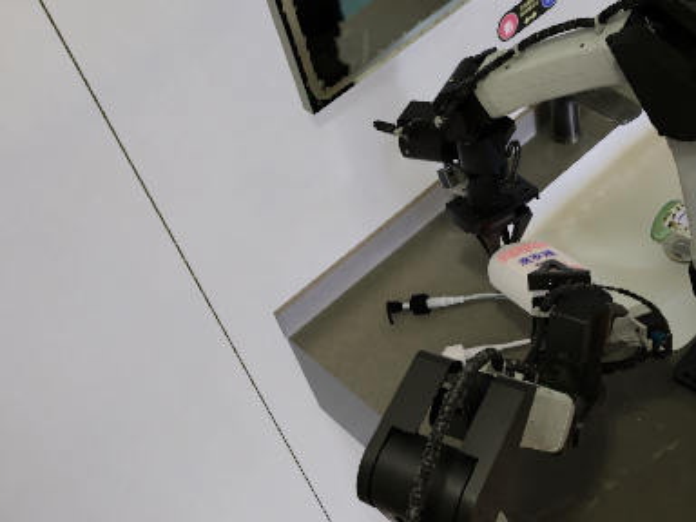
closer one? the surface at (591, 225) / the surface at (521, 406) Going with the surface at (521, 406).
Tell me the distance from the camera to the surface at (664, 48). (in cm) I'd say 81.8 cm.
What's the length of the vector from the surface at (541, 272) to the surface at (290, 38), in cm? That's roughly 38.6 cm.
